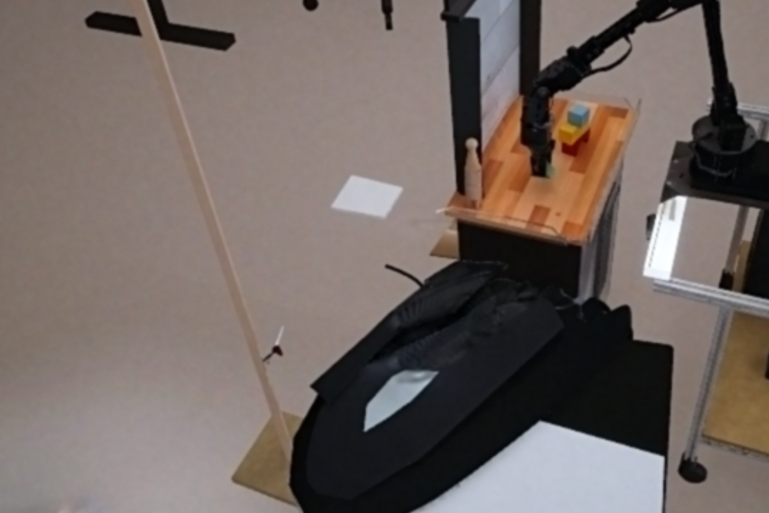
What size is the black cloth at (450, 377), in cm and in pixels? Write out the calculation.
Physical span ≈ 50.8 cm
Endpoints: (301, 509), (555, 286)
Span in pixels = √((555 - 301)² + (509 - 286)²) = 338 px
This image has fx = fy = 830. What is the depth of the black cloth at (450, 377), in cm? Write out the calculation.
Depth = focal length × physical span / span in pixels = 830 × 50.8 / 338 = 124.7 cm
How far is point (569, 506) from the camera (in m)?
1.084
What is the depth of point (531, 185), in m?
1.500
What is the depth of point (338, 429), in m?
1.167
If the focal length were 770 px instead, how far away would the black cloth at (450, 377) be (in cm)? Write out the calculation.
Depth = focal length × physical span / span in pixels = 770 × 50.8 / 338 = 115.7 cm
